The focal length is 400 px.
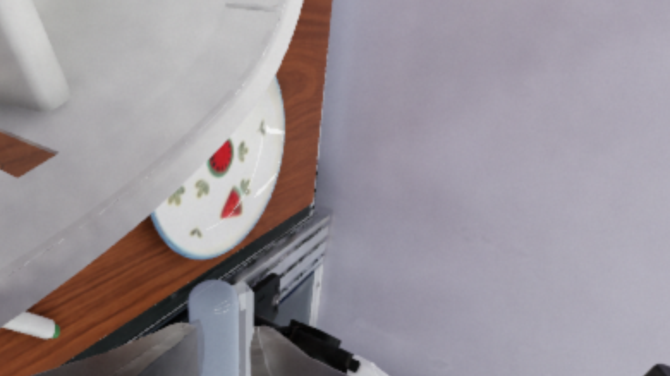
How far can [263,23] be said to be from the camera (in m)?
0.148

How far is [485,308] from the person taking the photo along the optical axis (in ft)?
2.130

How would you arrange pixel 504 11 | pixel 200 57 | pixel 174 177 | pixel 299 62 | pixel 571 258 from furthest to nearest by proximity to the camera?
pixel 571 258 → pixel 504 11 → pixel 299 62 → pixel 200 57 → pixel 174 177

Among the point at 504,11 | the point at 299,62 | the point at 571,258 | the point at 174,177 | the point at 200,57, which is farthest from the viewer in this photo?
the point at 571,258

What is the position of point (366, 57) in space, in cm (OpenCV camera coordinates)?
(3.8, -18.9, 61.0)

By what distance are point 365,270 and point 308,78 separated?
0.350m

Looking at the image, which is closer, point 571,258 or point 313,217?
point 571,258

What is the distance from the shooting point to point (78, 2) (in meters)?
0.171

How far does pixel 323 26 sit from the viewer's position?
53.9 centimetres

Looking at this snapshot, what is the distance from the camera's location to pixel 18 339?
226 mm

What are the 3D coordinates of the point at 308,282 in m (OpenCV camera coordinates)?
(-0.051, 0.160, 0.678)

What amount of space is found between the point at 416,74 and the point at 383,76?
0.146ft

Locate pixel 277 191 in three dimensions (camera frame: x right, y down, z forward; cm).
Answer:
(-8.0, 0.4, 52.0)

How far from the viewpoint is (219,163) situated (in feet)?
1.254

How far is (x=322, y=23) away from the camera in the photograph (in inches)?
20.95

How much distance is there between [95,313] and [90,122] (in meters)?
0.229

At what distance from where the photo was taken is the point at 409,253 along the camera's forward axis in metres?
0.672

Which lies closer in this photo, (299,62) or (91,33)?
(91,33)

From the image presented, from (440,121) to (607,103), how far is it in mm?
173

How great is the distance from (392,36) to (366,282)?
0.396 metres

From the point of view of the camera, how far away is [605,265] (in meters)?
0.575

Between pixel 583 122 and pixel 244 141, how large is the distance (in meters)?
0.398

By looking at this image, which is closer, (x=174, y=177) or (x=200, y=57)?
(x=174, y=177)
